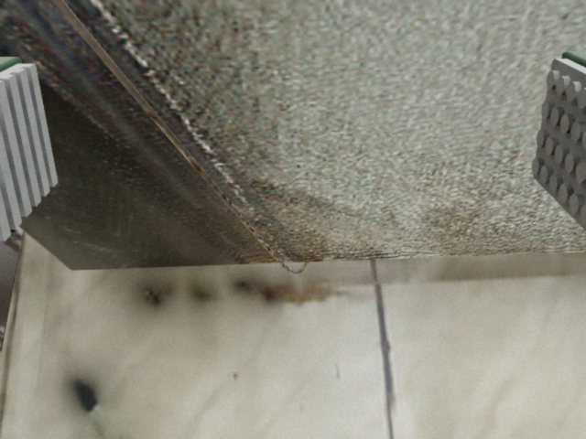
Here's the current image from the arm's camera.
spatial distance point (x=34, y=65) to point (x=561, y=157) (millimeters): 88
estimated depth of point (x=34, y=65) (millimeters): 102
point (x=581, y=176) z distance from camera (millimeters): 91
